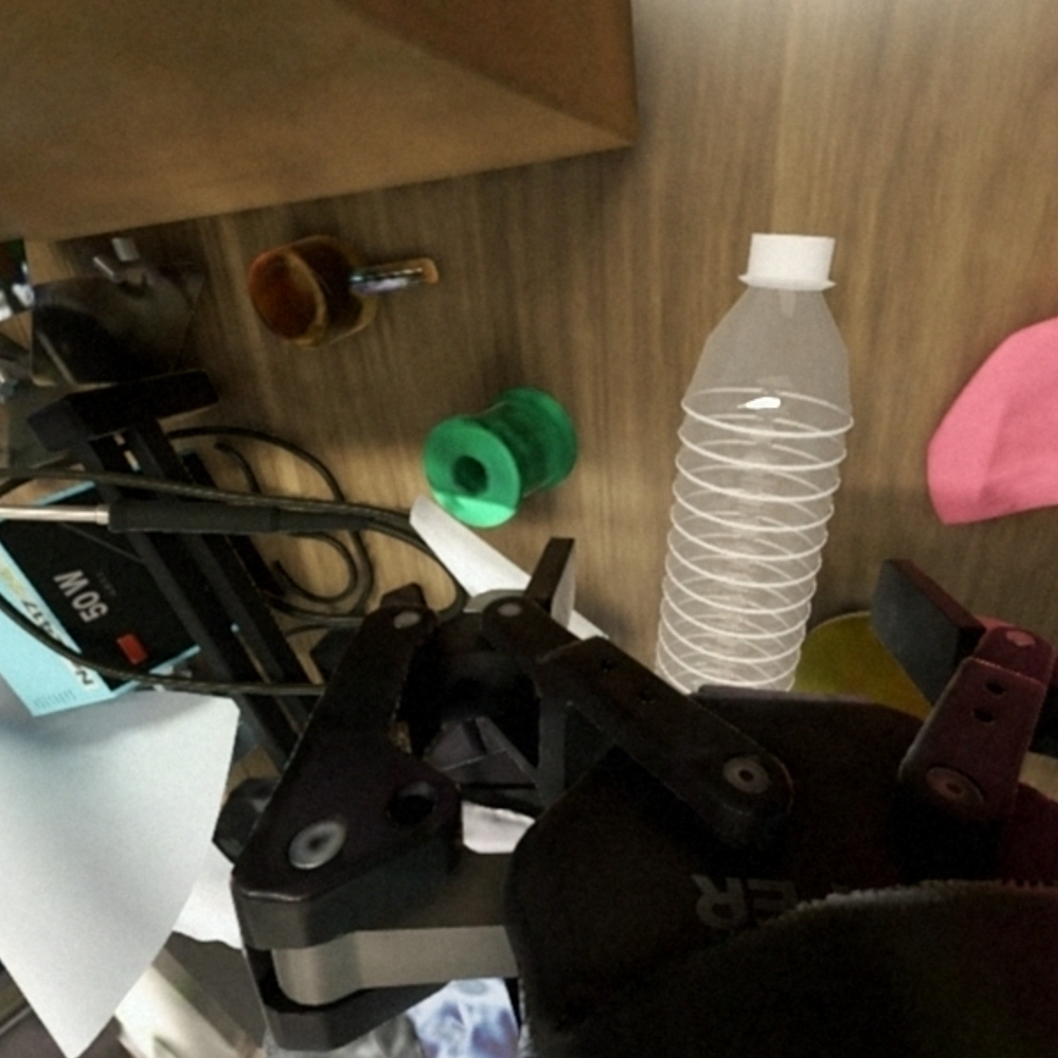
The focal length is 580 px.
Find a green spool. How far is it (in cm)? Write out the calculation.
Position in the image: (477, 492)
Edges: (432, 491), (571, 422)
Span in pixels = √((571 - 432)² + (491 - 422)²) = 155 px
Physical span ≈ 7.1 cm
Depth = focal length × physical span / span in pixels = 580 × 7.1 / 155 = 26.6 cm
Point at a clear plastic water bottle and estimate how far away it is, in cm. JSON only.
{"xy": [795, 412], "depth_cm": 18.4}
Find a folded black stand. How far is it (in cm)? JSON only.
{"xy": [72, 427], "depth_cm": 27.1}
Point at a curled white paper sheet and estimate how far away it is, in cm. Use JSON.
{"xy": [30, 805], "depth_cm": 31.2}
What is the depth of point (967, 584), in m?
0.244
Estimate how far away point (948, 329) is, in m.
0.211
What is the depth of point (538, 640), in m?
0.103
